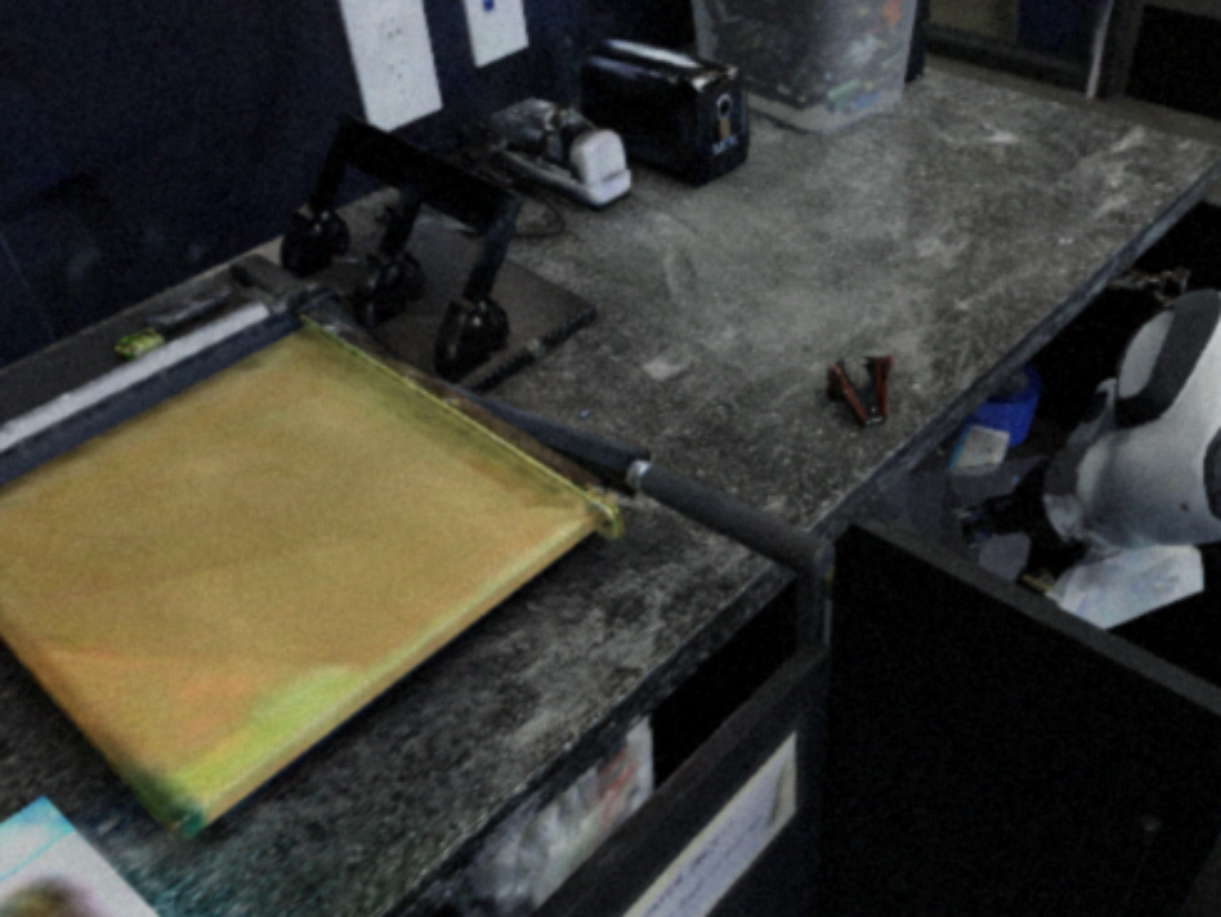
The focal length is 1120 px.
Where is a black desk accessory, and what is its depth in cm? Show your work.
Pixel: (439, 277)
Edge pixels: (309, 199), (573, 335)
Size in pixels = sqrt((573 - 309)^2 + (335 - 199)^2) = 297 px
Physical size: about 25.8 cm
Depth = focal length * physical size / size in pixels = 1120 * 25.8 / 297 = 97.3 cm
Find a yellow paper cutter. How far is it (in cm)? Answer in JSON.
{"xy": [170, 454], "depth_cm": 74.4}
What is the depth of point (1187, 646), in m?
1.444
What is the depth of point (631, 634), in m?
0.683
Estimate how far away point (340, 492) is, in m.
0.711
